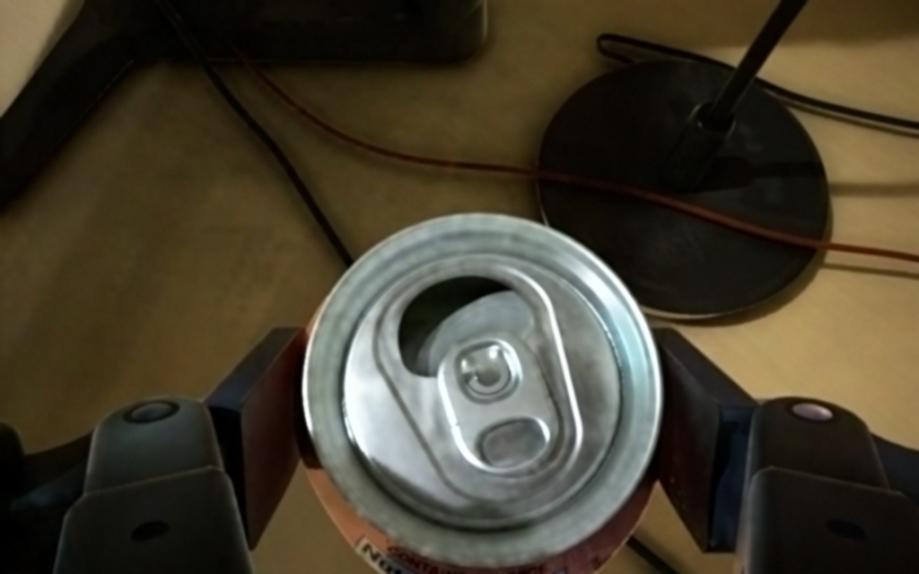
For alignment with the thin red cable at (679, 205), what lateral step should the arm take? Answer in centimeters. Right by 8.9 centimeters.
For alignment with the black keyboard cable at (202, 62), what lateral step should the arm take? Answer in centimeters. Left by 12.0 centimeters.
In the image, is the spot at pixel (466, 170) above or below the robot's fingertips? Above.
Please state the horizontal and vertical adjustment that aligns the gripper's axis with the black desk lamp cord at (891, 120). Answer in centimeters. Right by 19.7 centimeters / up by 5.2 centimeters.
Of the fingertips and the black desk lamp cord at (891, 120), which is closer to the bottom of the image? The fingertips.
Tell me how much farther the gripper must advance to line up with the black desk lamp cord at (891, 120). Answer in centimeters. 17.9 centimeters.
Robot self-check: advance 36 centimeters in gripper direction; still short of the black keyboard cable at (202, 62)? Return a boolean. False
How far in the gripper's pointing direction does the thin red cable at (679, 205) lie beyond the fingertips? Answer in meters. 0.141 meters.
